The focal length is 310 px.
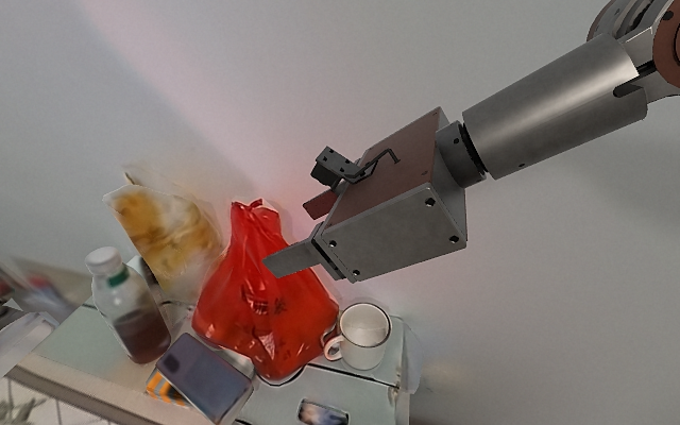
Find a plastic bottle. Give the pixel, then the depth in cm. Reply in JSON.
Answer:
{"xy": [122, 288], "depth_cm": 47.7}

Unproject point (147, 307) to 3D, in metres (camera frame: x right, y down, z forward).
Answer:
(-0.323, 0.159, 0.522)

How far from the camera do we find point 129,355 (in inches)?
21.99

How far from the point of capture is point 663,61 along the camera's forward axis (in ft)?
0.514

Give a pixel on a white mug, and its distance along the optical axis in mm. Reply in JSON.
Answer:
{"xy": [360, 352], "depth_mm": 530}

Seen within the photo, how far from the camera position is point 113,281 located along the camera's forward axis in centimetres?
46.8

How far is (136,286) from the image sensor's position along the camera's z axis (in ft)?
1.628

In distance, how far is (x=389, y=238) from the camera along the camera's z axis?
18.4cm

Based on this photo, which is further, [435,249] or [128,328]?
[128,328]

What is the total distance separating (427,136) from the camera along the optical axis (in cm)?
22.7

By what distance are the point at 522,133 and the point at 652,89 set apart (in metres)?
0.064

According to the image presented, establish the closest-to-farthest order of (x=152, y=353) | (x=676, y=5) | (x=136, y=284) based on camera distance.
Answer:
(x=676, y=5) → (x=136, y=284) → (x=152, y=353)

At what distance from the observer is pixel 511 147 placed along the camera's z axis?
0.184 metres

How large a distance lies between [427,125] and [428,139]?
3.6 centimetres

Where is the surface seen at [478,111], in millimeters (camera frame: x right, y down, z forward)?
(87, -63, 194)

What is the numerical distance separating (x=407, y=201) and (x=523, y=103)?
0.088m

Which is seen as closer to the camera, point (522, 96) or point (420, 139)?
point (522, 96)

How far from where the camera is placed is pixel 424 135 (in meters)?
0.234

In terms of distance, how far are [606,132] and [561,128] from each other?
26 mm
